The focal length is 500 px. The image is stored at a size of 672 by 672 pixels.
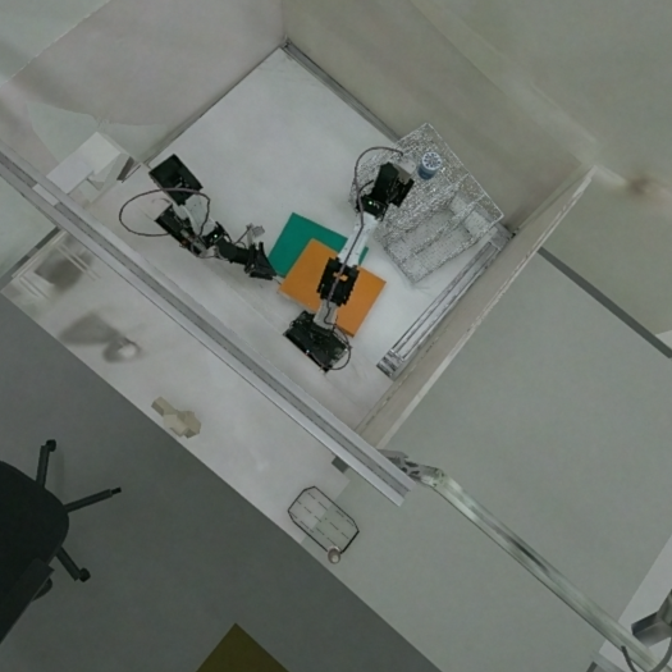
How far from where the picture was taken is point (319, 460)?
165.1 cm

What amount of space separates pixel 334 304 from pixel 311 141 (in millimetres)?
808

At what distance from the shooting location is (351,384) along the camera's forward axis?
5.606 ft

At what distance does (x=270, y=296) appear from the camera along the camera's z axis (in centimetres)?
174.9

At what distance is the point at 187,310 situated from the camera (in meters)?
0.710

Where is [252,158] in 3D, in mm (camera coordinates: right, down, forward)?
(-309, -661, 1848)

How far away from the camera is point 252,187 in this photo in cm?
182.5

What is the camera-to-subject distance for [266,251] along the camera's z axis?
178.1cm

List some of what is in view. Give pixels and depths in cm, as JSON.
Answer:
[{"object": "white wire desk organizer", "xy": [452, 186], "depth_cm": 162.8}, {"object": "green folder", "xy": [295, 238], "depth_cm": 178.8}]

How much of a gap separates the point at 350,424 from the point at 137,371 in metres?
0.732

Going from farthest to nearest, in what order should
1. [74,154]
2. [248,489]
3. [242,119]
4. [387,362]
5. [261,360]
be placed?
[242,119] > [387,362] > [248,489] > [74,154] > [261,360]

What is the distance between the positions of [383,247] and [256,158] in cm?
57.9

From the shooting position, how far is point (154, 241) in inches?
69.12

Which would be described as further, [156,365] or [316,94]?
[316,94]

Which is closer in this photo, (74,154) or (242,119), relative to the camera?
(74,154)

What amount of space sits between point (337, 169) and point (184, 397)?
994mm

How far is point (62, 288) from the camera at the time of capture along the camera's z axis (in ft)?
5.571

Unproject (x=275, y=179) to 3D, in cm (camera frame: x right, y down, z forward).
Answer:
(-22.2, -57.7, 183.8)
